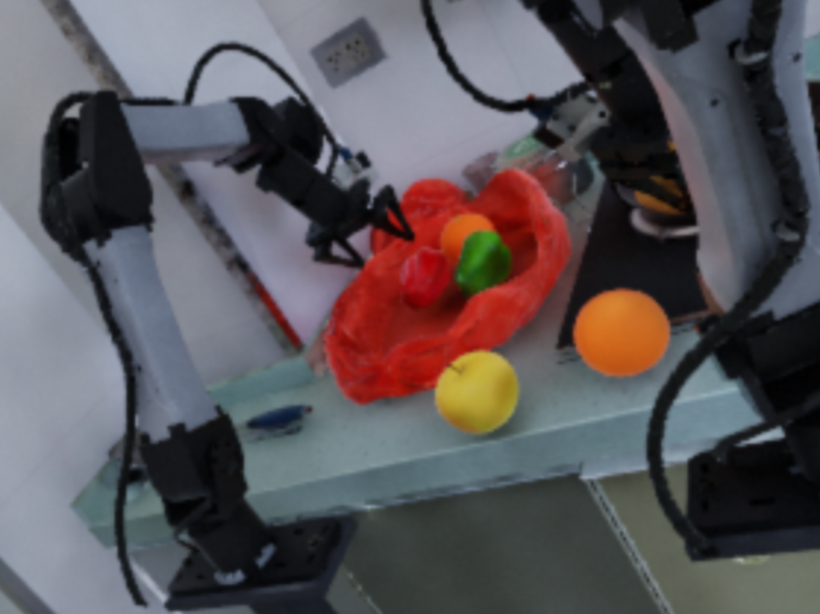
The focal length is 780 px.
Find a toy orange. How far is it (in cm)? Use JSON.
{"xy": [630, 348], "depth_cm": 65.1}
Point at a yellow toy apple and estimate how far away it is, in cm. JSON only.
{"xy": [471, 401], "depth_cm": 70.0}
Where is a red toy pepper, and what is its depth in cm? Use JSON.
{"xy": [433, 271], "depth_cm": 103.8}
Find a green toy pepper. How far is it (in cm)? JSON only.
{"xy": [483, 254], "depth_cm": 96.2}
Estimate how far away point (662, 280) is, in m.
0.77
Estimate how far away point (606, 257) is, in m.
0.88
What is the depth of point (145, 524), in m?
1.03
